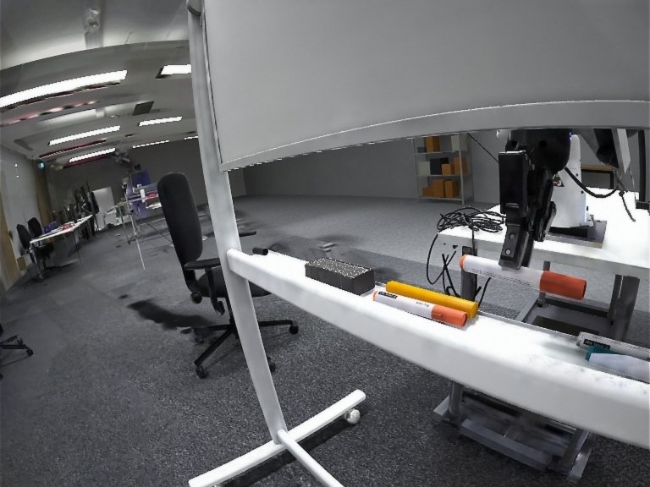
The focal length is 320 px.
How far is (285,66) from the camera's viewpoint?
390mm

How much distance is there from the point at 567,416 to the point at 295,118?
0.46 m

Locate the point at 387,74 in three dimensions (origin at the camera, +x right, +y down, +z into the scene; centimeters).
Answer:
(6.0, -16.3, 27.1)

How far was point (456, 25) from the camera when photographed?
199 millimetres

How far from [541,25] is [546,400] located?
29.6 centimetres

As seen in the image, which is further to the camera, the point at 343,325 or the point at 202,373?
the point at 202,373

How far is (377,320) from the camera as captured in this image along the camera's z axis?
358 millimetres

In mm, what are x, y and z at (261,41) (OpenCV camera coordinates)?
(-99, -317, 418)

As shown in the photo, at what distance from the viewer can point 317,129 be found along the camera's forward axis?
37.6cm

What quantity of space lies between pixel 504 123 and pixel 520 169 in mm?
55

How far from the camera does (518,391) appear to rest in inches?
8.77

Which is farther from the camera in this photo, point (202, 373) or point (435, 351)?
point (202, 373)

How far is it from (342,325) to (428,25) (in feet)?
1.20

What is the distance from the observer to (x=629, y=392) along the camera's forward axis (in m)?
0.14

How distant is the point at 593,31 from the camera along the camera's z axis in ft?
0.39

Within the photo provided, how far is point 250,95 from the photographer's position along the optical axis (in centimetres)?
48.7

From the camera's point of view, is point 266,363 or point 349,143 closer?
point 349,143
